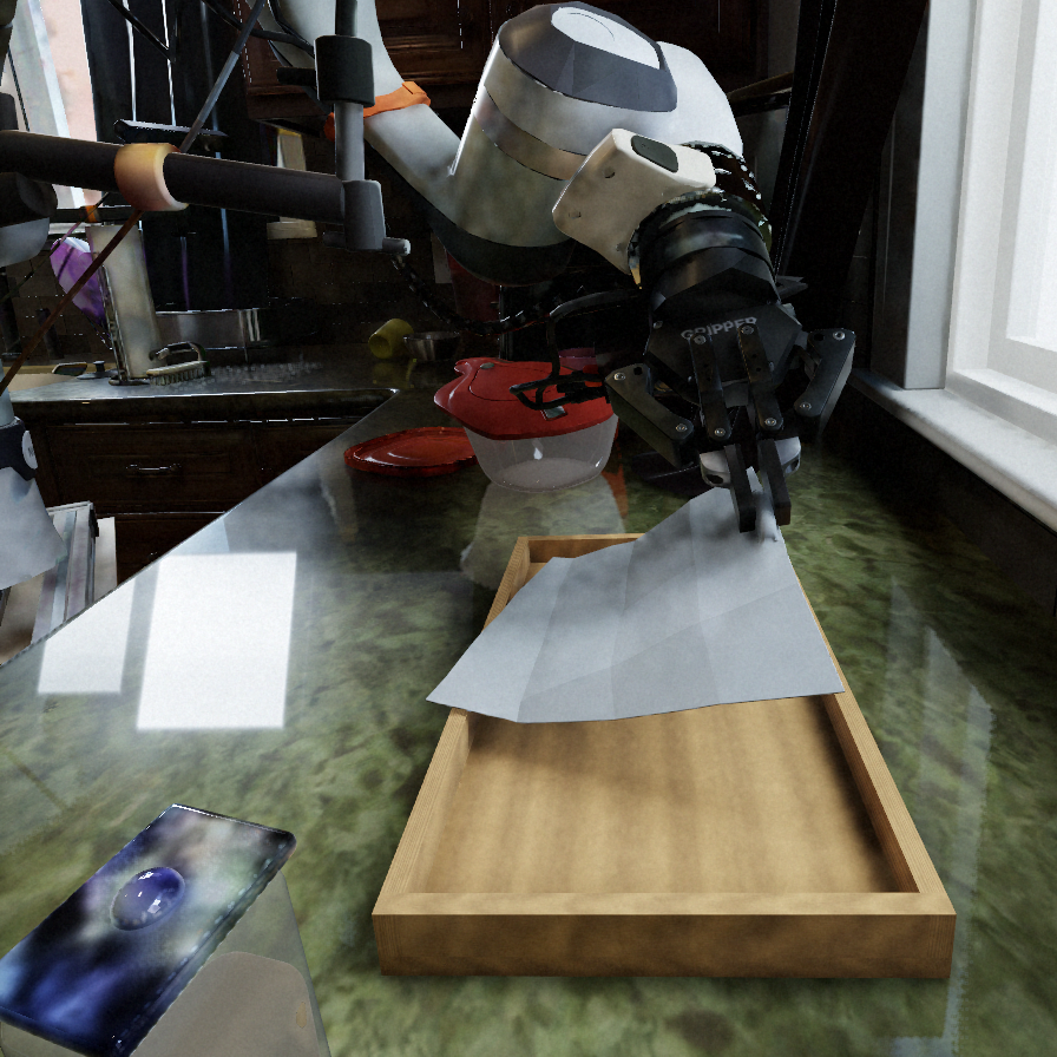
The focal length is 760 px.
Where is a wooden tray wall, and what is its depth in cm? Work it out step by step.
Pixel: (861, 926)
Opposite edges: (398, 928), (928, 928)
Apparent size = 928 - 398 = 530 px
Real size ~ 16.4 cm
Distance = focal length * real size / apparent size = 760 * 16.4 / 530 = 23.5 cm
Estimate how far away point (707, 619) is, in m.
0.317
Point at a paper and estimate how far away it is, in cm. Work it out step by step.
Pixel: (727, 638)
Opposite edges: (465, 710), (797, 579)
Apparent size = sqrt((797 - 465)**2 + (710 - 579)**2) = 357 px
Real size ~ 15.7 cm
Distance = focal length * real size / apparent size = 760 * 15.7 / 357 = 33.4 cm
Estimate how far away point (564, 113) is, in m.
0.429
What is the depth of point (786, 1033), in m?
0.221
